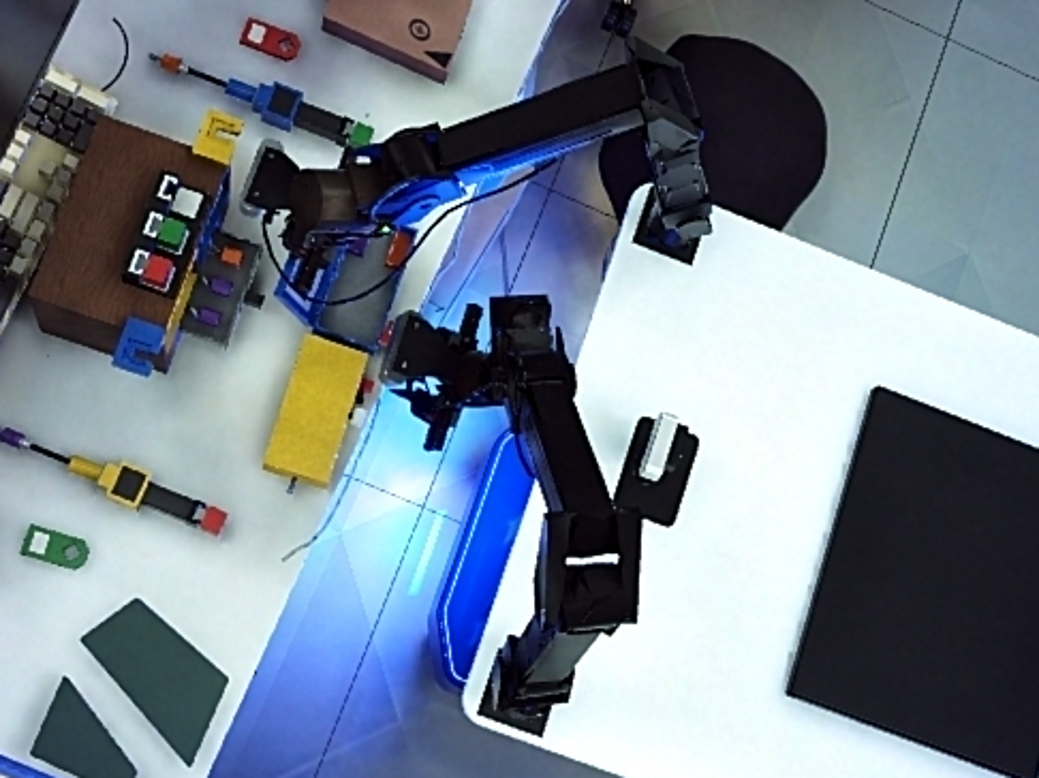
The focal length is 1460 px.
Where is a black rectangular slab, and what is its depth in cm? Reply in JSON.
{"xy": [954, 511], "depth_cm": 175.6}
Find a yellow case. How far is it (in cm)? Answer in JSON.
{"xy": [304, 428], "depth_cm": 162.3}
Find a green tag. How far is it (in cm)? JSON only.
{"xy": [50, 546], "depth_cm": 157.8}
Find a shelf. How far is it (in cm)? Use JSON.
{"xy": [116, 150], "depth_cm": 155.6}
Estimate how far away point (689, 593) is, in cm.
170.2
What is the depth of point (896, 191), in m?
2.710
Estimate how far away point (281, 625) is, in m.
2.360
